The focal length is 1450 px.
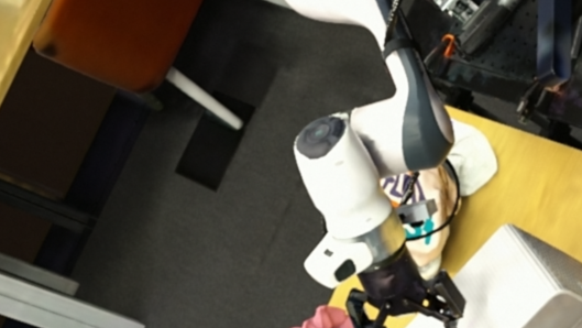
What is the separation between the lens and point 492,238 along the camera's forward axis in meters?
1.980

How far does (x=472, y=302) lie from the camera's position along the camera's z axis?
1.957 metres

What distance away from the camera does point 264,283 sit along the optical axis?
12.693ft

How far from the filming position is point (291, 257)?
383.1 cm

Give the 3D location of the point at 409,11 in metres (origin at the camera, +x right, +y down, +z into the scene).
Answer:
(0.222, -0.285, 2.699)

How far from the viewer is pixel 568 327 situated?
2.160m

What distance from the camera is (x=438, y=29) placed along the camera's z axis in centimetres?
262.5

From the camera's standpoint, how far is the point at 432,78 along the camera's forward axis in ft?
8.378

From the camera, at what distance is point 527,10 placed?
8.068ft

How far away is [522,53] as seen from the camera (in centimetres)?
243.3

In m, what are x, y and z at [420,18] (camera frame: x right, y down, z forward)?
(0.240, -0.270, 2.670)
